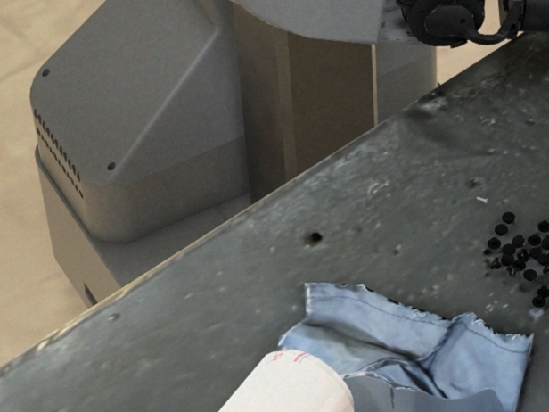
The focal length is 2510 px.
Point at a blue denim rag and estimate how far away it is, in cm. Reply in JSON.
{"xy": [445, 367], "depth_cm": 200.4}
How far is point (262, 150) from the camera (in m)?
2.92
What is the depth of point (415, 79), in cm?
310.8
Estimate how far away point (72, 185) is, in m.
3.03
